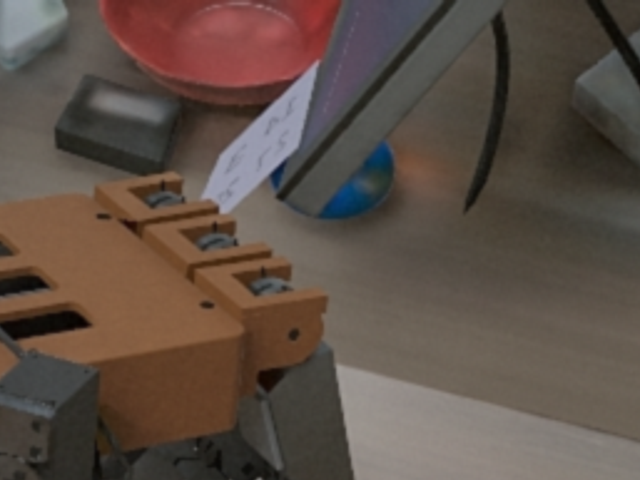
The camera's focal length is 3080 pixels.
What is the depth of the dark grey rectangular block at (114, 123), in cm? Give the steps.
True size ≈ 7.1 cm
Edges: (65, 107), (176, 144)
Size in the image = √((176 − 65)² + (144 − 107)²) = 117 px
Depth = focal length × true size ÷ size in the image = 3080 × 7.1 ÷ 117 = 186.9 cm
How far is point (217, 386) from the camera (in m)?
0.993
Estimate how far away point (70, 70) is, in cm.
187.1
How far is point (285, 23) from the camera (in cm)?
189.4
